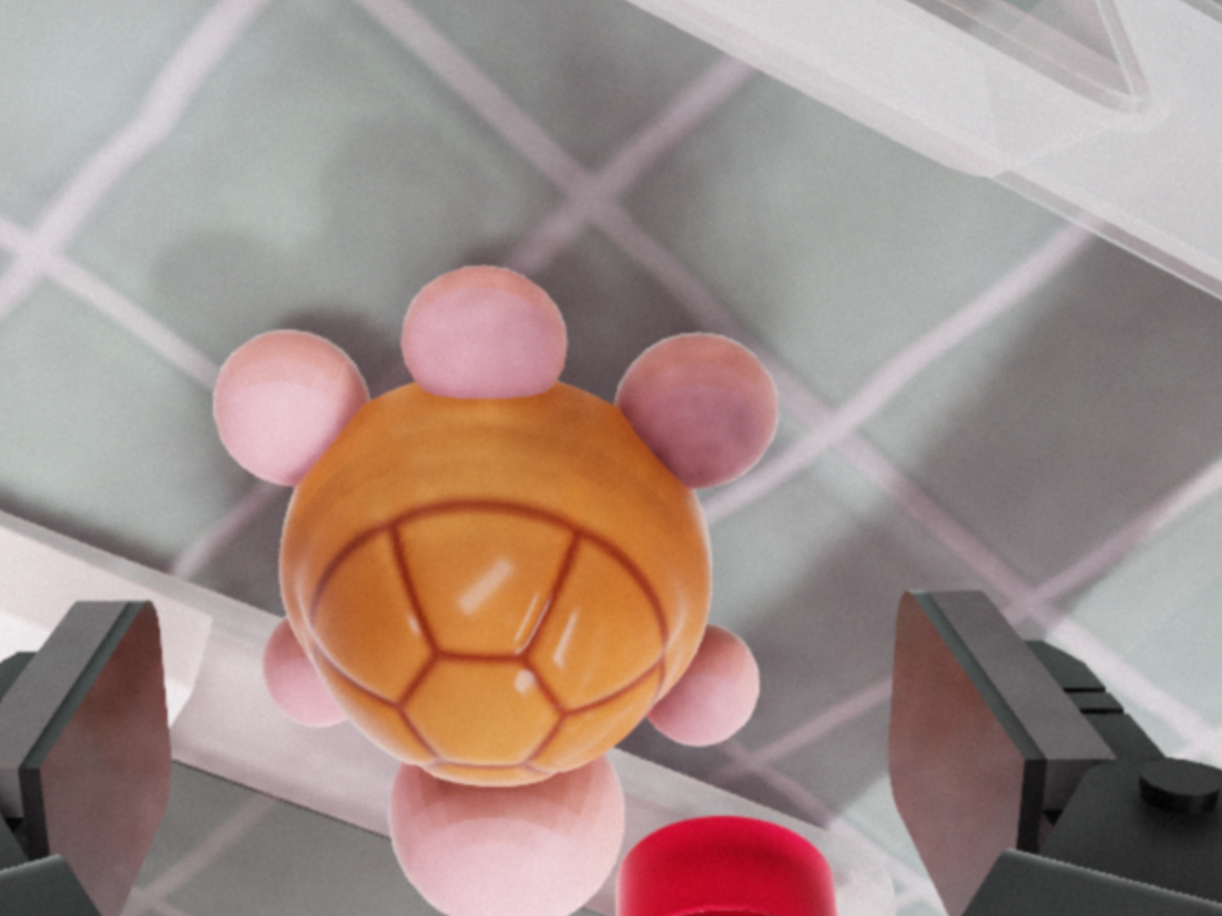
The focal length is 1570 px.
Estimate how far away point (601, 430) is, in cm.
15.4
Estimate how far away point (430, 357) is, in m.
0.15
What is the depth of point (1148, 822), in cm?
10.1
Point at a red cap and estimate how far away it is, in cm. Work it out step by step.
Location: (773, 882)
Opposite edges: (615, 913), (837, 913)
Size in pixels = 837 - 615 = 222 px
Actual size ≈ 2.9 cm
Depth = focal length * actual size / size in pixels = 1570 * 2.9 / 222 = 20.5 cm
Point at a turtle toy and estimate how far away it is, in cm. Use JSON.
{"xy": [416, 558], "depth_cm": 15.0}
